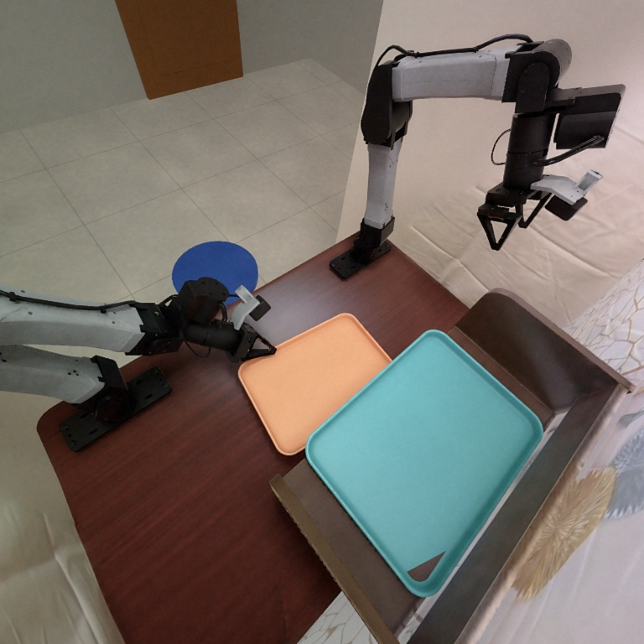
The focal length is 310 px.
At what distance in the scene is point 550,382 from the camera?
17.83 inches

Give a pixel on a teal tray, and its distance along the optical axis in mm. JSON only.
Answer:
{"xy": [432, 473], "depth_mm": 414}

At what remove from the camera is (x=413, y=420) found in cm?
44.6

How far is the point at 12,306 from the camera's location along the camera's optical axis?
0.334 meters

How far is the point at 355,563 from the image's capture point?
1.172 feet

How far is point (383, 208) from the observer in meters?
0.729

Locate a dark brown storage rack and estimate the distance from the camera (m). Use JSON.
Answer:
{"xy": [519, 357], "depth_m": 0.471}

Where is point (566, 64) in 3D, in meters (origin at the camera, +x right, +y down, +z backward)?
(0.327, -0.345, -0.419)

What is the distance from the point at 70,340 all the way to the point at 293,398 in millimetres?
370

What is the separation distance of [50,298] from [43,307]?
0.023 metres

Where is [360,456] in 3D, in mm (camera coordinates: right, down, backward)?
(52, 178, -414)

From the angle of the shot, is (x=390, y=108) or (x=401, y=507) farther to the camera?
(x=390, y=108)

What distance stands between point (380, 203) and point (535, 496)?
61.2 centimetres

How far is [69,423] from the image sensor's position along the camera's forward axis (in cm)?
60.9

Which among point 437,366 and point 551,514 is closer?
point 551,514

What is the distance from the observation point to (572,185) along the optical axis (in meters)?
0.489

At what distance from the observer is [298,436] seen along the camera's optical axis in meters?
0.583

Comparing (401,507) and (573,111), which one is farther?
(573,111)

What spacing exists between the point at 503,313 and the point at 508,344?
5.5 centimetres
